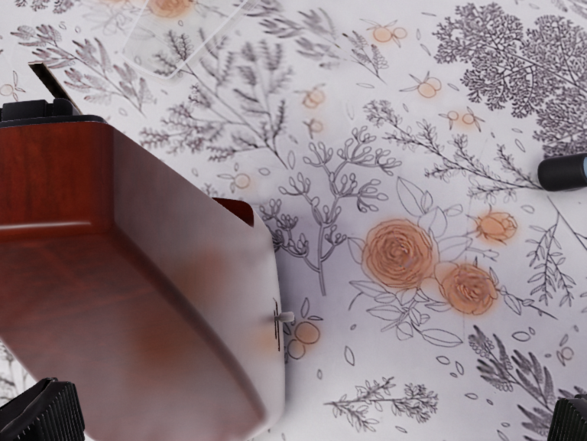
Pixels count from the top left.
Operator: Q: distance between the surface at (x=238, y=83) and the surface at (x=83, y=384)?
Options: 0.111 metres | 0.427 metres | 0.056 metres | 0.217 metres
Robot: 0.217 metres
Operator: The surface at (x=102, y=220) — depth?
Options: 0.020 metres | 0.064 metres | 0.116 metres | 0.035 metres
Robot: 0.116 metres
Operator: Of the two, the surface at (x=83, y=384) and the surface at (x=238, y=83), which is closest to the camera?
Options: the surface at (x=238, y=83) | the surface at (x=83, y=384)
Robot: the surface at (x=83, y=384)
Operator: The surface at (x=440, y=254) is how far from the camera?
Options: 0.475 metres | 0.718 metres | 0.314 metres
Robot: 0.314 metres
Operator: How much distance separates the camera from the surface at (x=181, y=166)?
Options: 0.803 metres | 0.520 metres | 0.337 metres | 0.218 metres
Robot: 0.337 metres
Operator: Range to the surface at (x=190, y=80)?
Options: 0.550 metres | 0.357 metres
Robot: 0.357 metres
